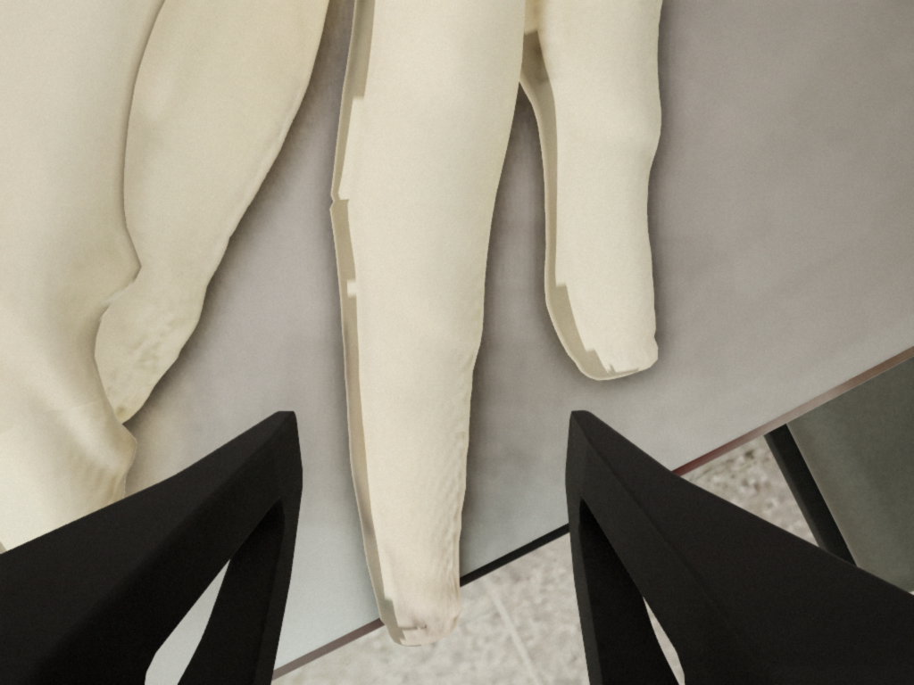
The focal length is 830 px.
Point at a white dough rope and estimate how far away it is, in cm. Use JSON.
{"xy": [403, 379], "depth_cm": 17.3}
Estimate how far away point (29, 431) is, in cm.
15.6
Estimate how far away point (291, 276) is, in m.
0.19
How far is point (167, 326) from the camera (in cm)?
17.9
